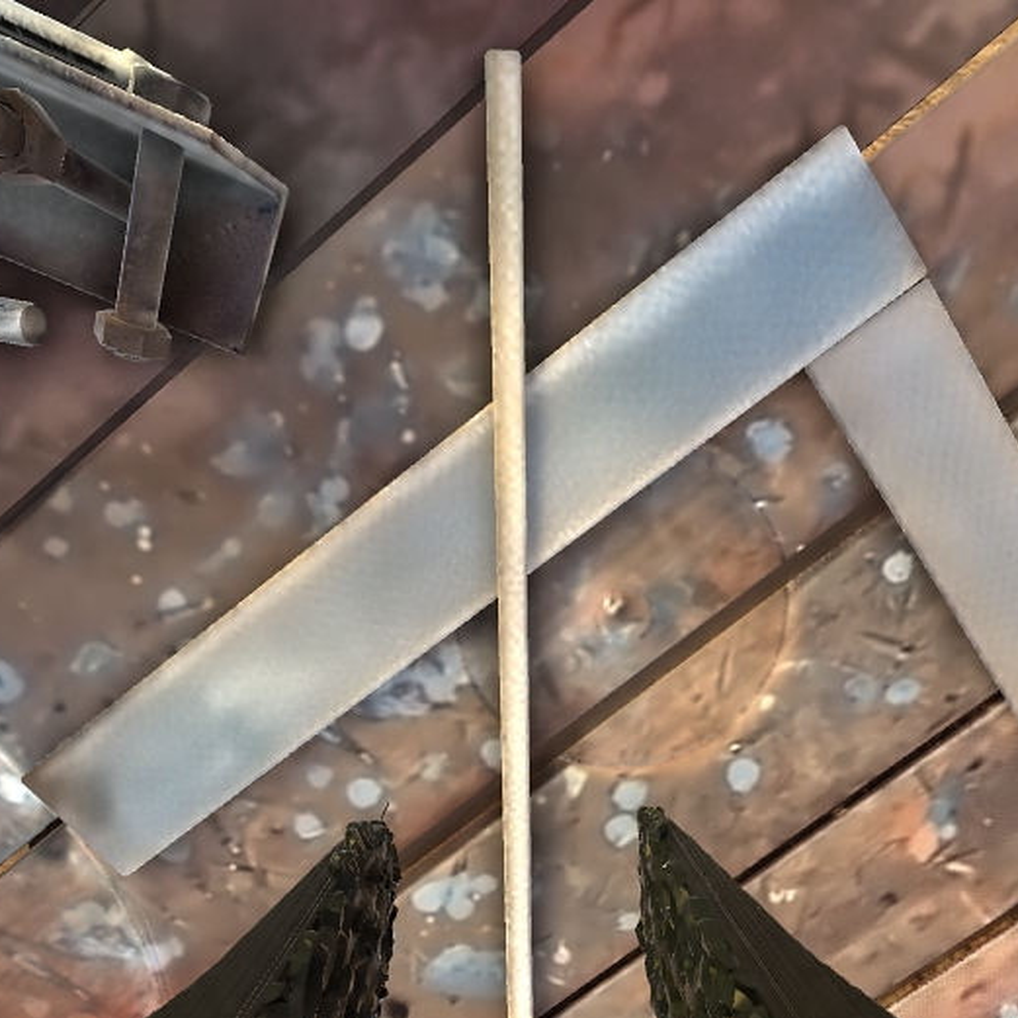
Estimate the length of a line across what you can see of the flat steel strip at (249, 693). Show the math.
True size ≈ 15.8 cm
Edges: (76, 832), (495, 498)
Size in pixels = sqrt((495 - 76)^2 + (832 - 498)^2) = 536 px
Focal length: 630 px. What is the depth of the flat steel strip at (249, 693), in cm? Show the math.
Depth = focal length * true size / size in pixels = 630 * 15.8 / 536 = 18.6 cm
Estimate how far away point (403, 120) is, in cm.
15.3
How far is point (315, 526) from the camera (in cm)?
17.3
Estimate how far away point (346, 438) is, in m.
0.169
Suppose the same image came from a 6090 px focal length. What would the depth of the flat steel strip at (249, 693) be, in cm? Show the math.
Depth = focal length * true size / size in pixels = 6090 * 15.8 / 536 = 179.5 cm
